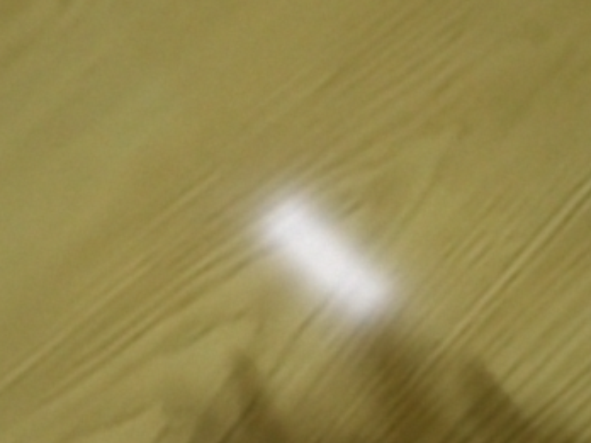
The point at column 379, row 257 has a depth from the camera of 0.157 m.
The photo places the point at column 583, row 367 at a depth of 0.145 m.
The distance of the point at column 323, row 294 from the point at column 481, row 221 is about 0.066 m.
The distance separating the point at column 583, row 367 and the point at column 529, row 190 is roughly 0.068 m.
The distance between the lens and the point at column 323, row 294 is 0.161 m.
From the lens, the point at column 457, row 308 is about 0.153 m away.
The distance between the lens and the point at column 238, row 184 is 0.167 m.
